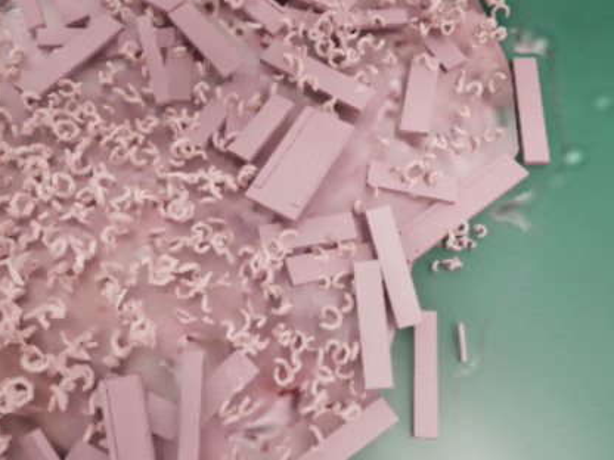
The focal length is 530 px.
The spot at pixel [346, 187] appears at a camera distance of 0.13 metres.
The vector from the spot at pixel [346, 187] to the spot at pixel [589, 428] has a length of 0.07 metres.
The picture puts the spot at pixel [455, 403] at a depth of 0.11 metres.
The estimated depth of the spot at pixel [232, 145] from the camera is 0.12 metres.
